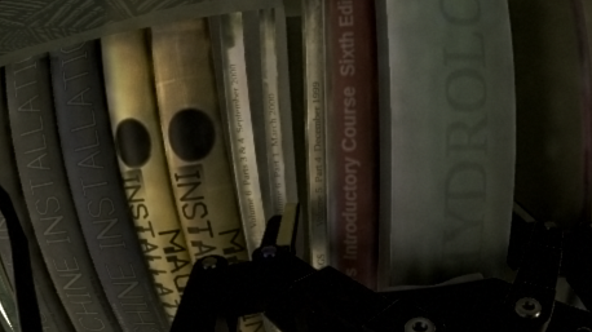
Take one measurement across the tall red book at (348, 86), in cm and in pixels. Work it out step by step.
Physical span ~ 1.9 cm
Edge pixels: (324, 87), (378, 86)
Apparent span = sqrt((378 - 324)**2 + (87 - 86)**2) = 54 px
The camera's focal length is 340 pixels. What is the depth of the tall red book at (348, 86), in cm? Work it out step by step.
Depth = focal length * physical span / apparent span = 340 * 1.9 / 54 = 12.0 cm
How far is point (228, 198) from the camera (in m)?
0.151
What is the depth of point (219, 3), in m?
0.100
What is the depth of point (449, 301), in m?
0.078
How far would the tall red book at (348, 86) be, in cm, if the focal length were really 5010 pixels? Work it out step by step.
Depth = focal length * physical span / apparent span = 5010 * 1.9 / 54 = 176.3 cm
